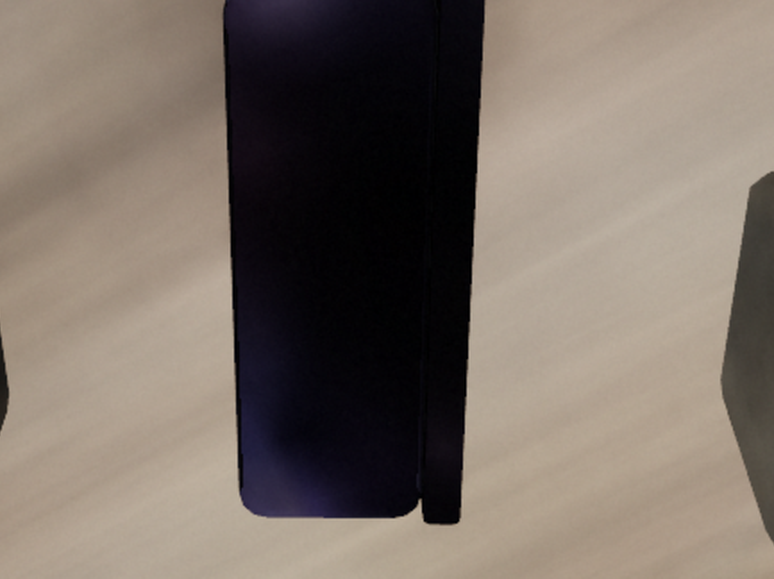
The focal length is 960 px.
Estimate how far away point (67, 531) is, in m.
0.26
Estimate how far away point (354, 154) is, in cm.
9.0
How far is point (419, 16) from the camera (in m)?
0.09
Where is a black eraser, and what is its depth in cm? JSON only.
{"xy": [333, 209], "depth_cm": 9.1}
